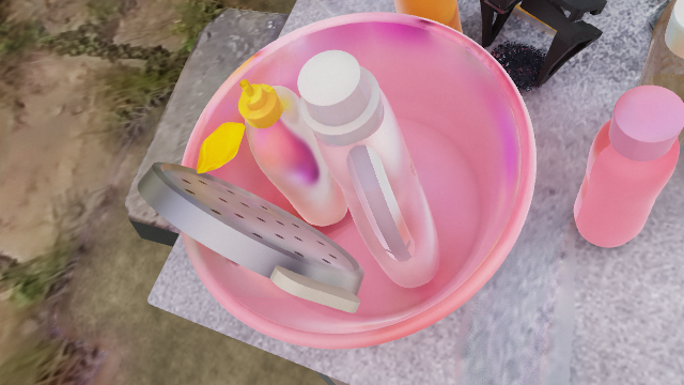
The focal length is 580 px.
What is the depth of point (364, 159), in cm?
43.3
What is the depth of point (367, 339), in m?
0.478
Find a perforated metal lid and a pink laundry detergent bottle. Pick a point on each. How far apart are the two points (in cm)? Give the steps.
Perforated metal lid: pixel (254, 219), depth ≈ 45.7 cm
Pink laundry detergent bottle: pixel (379, 178), depth ≈ 43.5 cm
Gap across the image ≈ 10.2 cm
Depth gap = 45.7 - 43.5 = 2.2 cm
Distance = sqrt(gap across the image^2 + depth gap^2) = sqrt(10.2^2 + 2.2^2) = 10.4 cm
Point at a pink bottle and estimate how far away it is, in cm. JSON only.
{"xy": [624, 214], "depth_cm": 50.0}
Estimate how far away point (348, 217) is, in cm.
67.5
